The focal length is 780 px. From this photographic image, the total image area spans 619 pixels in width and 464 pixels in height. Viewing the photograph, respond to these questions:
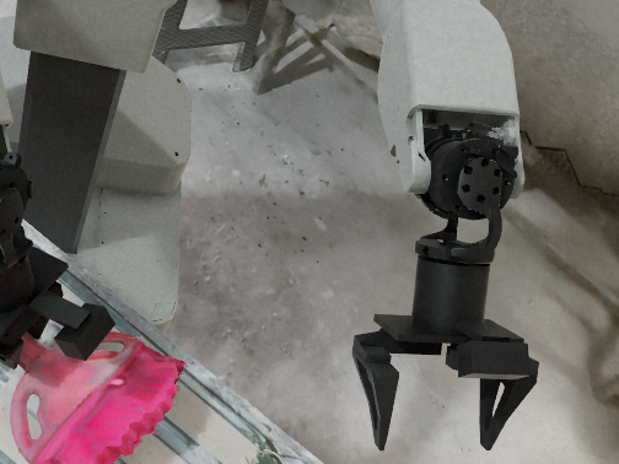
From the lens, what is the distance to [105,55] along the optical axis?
97.0 centimetres

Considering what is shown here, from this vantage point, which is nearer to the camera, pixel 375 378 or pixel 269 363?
pixel 375 378

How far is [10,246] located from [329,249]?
4.572 ft

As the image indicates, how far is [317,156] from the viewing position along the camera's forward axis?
6.865 ft

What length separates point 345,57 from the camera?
7.626ft

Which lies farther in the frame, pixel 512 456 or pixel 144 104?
pixel 512 456

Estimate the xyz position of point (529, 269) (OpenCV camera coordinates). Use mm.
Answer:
(610, 103, 2182)

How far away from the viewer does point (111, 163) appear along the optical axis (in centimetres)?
143.8

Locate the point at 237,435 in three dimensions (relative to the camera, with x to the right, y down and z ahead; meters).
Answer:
(-0.078, 0.220, 0.852)

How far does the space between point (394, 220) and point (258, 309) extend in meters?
0.497

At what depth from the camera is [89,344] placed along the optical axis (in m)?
0.649

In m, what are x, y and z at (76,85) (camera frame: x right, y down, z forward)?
(-0.310, -0.195, 1.036)

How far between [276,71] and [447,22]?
1582mm

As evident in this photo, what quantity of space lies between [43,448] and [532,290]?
5.490ft

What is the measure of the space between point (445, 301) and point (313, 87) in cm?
167.7

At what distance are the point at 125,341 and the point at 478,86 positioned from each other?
42.6 cm

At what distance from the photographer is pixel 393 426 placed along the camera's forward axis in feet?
5.809

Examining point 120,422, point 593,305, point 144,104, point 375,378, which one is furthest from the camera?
point 593,305

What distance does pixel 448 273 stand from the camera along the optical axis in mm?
600

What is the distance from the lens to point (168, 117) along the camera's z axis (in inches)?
58.16

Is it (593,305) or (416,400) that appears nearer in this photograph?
(416,400)

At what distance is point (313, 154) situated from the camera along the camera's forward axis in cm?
209.2

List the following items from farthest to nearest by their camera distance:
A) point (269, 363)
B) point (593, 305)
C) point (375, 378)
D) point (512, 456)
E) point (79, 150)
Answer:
point (593, 305)
point (512, 456)
point (269, 363)
point (79, 150)
point (375, 378)
